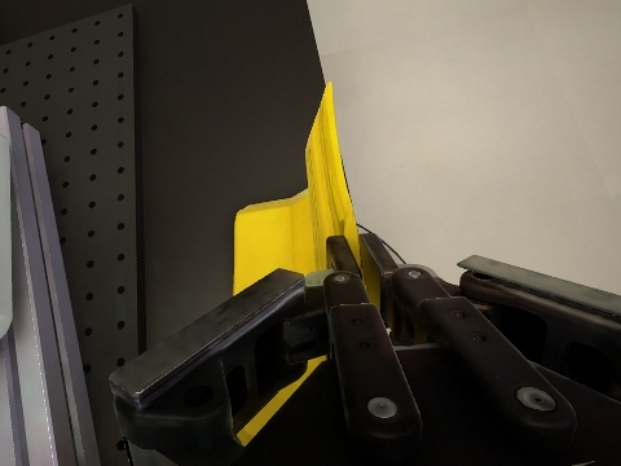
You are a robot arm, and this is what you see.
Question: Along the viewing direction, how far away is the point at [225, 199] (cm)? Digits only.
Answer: 31.8

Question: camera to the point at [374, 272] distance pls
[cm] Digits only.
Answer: 14.4

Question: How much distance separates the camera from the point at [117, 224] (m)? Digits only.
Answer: 0.310

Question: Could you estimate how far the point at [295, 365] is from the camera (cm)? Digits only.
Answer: 12.2

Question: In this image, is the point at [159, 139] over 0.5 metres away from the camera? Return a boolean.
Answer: false

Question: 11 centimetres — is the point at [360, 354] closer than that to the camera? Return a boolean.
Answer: true

